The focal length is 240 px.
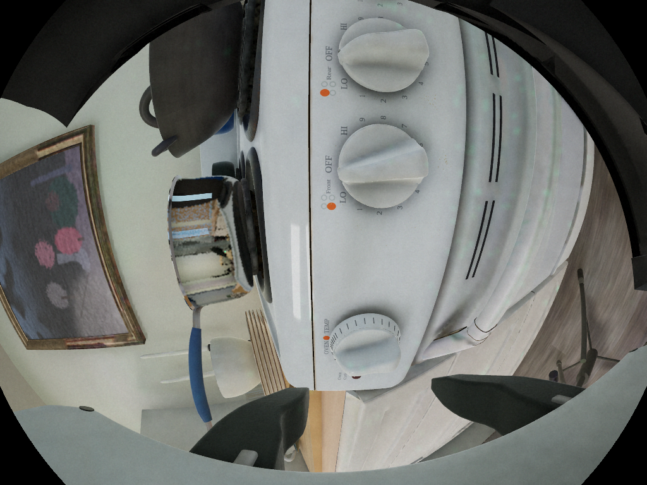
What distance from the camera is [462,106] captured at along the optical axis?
0.12m

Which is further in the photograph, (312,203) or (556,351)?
(556,351)

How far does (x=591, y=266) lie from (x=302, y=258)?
0.92m

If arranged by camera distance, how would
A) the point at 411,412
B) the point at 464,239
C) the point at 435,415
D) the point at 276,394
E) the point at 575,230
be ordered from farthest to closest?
the point at 575,230, the point at 435,415, the point at 411,412, the point at 464,239, the point at 276,394

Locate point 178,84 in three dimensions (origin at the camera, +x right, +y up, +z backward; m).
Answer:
(-0.129, 0.140, -0.158)

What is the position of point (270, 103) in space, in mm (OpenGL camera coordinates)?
(-32, 84, -129)

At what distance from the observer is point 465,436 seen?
0.71m

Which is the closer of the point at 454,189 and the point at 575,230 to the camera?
the point at 454,189

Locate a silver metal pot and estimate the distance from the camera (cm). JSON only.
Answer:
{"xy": [218, 247], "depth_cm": 21.7}

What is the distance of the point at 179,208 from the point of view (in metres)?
0.21

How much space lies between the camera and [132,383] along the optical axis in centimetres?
71.4

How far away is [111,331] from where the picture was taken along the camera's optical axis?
0.61 meters

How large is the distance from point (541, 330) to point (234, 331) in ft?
3.85

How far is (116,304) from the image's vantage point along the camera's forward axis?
59.0 cm

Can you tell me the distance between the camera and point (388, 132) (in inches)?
4.82

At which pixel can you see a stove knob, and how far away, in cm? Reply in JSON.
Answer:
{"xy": [380, 45], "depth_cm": 8.9}

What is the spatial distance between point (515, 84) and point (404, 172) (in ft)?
0.53

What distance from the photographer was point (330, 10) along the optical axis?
101 mm

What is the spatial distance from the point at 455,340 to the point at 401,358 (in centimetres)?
5.4
